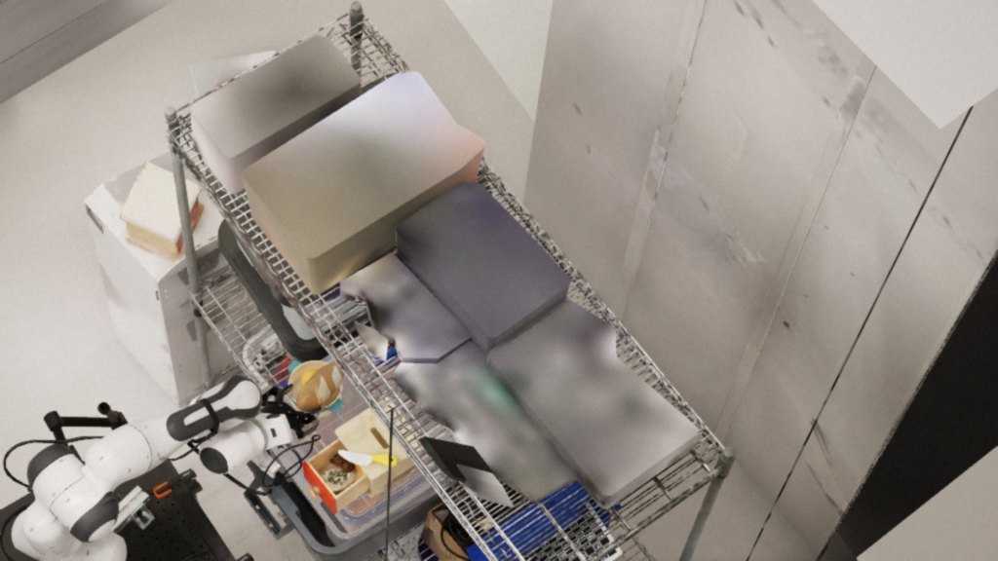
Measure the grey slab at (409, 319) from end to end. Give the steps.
Actual span ≈ 26.5 cm
Opposite edges: (363, 268), (444, 358)
Apparent span = √((444 - 363)² + (358 - 268)²) = 121 px
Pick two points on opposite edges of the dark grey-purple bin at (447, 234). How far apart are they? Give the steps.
Actual span ≈ 23.3 cm
Opposite edges: (438, 300), (522, 227)
Apparent span = √((522 - 438)² + (300 - 227)²) = 111 px
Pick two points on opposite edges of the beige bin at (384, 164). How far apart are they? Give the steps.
Actual span ≈ 46.2 cm
Opposite edges: (269, 239), (454, 120)
Apparent span = √((454 - 269)² + (239 - 120)²) = 220 px
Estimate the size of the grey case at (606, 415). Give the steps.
Actual span ≈ 41.0 cm
Opposite edges: (533, 322), (654, 476)
Apparent span = √((654 - 533)² + (476 - 322)²) = 196 px
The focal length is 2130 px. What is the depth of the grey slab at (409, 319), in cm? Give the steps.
Distance = focal length · actual span / apparent span = 2130 · 26.5 / 121 = 466.5 cm
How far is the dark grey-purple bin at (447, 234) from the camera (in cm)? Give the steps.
Distance = focal length · actual span / apparent span = 2130 · 23.3 / 111 = 447.1 cm
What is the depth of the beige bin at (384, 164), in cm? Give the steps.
Distance = focal length · actual span / apparent span = 2130 · 46.2 / 220 = 447.3 cm
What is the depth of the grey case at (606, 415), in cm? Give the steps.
Distance = focal length · actual span / apparent span = 2130 · 41.0 / 196 = 445.6 cm
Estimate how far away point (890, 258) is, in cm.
466.2
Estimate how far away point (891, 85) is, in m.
4.269
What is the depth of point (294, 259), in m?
4.450
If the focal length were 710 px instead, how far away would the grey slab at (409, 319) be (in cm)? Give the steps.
Distance = focal length · actual span / apparent span = 710 · 26.5 / 121 = 155.5 cm
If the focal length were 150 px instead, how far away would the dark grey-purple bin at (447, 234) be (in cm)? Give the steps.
Distance = focal length · actual span / apparent span = 150 · 23.3 / 111 = 31.5 cm
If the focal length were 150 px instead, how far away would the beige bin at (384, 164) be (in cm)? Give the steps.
Distance = focal length · actual span / apparent span = 150 · 46.2 / 220 = 31.5 cm
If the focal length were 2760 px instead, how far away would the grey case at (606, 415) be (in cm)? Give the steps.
Distance = focal length · actual span / apparent span = 2760 · 41.0 / 196 = 577.3 cm
